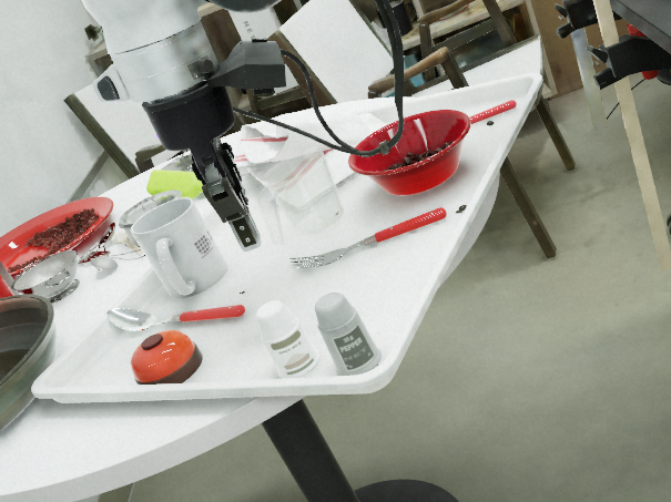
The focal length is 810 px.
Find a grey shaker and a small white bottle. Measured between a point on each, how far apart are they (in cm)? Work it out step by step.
Grey shaker: pixel (343, 331), depth ~ 70.1 cm
Small white bottle: pixel (293, 356), depth ~ 74.4 cm
Difference in the image plane ~ 5.7 cm
Depth difference = 74.4 - 70.1 = 4.3 cm
Straight-line distance = sqrt(difference in the image plane**2 + depth difference**2) = sqrt(5.7**2 + 4.3**2) = 7.1 cm
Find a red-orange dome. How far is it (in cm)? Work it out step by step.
Pixel: (148, 368)
Edge pixels: (132, 357), (202, 357)
Size in pixels = 202 - 132 = 70 px
Physical size ~ 6.9 cm
Distance = focal length * physical size / size in pixels = 810 * 6.9 / 70 = 79.8 cm
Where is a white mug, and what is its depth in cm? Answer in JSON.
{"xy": [178, 247], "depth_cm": 95.3}
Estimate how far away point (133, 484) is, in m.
1.958
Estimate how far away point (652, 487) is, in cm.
142.8
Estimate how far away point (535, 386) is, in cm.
176.0
